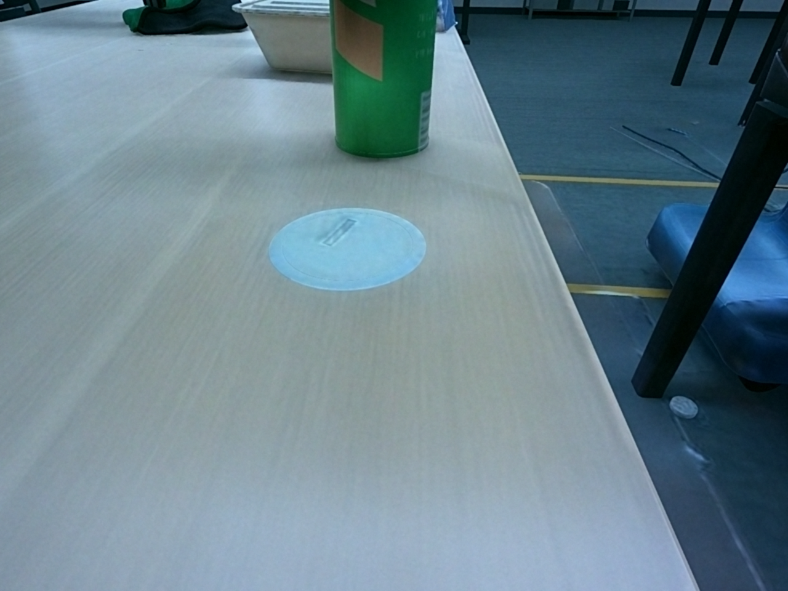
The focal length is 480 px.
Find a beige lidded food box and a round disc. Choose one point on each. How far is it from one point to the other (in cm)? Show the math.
Beige lidded food box: at (311, 39), depth ≈ 46.3 cm
Round disc: at (303, 248), depth ≈ 22.3 cm
Difference in the image plane ≈ 22.8 cm
Depth difference = 46.3 − 22.3 = 24.0 cm
Total distance = √(difference in the image plane² + depth difference²) = √(22.8² + 24.0²) = 33.1 cm
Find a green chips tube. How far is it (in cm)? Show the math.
Pixel: (364, 47)
Opposite edges: (333, 79), (432, 79)
Size in the image = 432 − 333 = 99 px
True size ≈ 6.1 cm
Distance = focal length × true size / size in the image = 480 × 6.1 / 99 = 29.6 cm
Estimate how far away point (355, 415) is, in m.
0.147
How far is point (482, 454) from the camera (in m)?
0.137
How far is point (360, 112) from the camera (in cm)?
29.7
